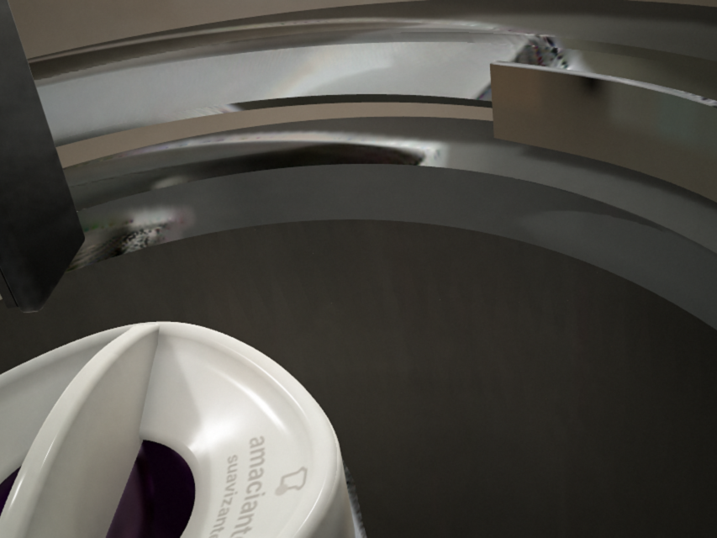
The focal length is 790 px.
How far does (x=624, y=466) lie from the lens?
429mm

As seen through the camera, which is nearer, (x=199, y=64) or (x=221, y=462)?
(x=221, y=462)

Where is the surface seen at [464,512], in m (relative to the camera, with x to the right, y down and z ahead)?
(0.071, 0.163, 0.529)

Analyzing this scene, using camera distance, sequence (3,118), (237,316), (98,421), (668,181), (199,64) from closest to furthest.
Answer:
(3,118), (98,421), (668,181), (199,64), (237,316)

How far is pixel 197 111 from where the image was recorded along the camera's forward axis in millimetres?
354

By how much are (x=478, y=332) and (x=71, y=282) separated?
0.225 m

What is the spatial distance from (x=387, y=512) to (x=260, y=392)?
363 millimetres

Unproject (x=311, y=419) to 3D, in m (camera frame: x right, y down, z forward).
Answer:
(-0.012, 0.038, 0.197)

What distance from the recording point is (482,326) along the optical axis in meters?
0.438

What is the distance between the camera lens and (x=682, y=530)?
1.362 ft

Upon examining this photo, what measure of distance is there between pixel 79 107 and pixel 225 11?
15.4 centimetres

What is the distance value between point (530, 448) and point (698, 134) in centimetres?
27.2

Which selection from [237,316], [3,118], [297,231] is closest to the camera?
[3,118]

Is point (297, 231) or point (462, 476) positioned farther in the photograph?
point (462, 476)

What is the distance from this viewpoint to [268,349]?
1.565 ft

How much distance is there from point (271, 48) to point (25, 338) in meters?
0.212

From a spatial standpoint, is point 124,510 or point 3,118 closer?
point 3,118

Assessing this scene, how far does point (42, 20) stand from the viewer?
0.478 meters

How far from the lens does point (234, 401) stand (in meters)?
0.216

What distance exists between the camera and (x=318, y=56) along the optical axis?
34.0 cm

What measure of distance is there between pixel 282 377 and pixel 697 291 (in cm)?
14.3

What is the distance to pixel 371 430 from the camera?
1.669ft

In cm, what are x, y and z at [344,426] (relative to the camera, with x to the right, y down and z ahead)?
(-0.9, 10.2, 50.9)
